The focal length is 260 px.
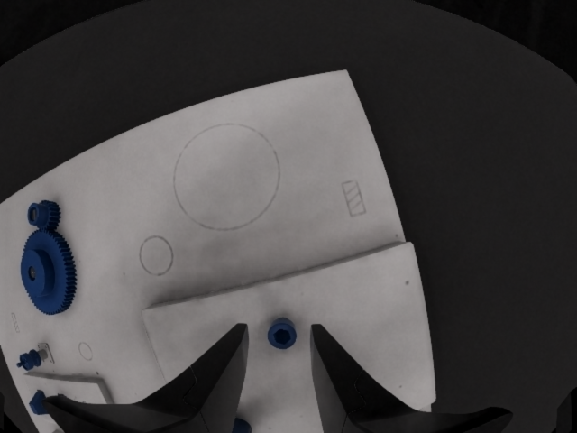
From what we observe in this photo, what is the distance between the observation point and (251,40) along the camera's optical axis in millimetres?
157

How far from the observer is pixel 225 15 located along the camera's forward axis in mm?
160

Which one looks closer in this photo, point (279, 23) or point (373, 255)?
point (373, 255)

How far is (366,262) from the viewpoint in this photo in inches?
4.88

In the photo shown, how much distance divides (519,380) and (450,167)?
0.201 meters

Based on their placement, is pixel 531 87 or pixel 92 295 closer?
pixel 92 295

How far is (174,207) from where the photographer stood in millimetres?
140

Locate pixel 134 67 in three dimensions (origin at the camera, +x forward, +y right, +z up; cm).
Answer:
(15.6, -11.9, 11.6)

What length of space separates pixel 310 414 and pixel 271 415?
0.070ft

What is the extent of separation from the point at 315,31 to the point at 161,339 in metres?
0.223

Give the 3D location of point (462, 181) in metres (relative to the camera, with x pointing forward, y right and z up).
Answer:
(0.148, 0.116, 0.023)

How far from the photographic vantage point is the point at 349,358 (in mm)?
72

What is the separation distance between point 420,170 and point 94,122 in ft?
0.767

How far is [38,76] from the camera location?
6.26 inches

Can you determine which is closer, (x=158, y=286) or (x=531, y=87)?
(x=158, y=286)

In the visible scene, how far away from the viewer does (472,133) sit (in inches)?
5.98

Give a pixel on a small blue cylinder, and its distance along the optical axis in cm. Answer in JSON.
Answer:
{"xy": [277, 330], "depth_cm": 10.6}

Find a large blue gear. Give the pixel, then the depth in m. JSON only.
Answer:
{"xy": [52, 300], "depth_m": 0.124}

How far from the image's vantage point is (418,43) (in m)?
0.159
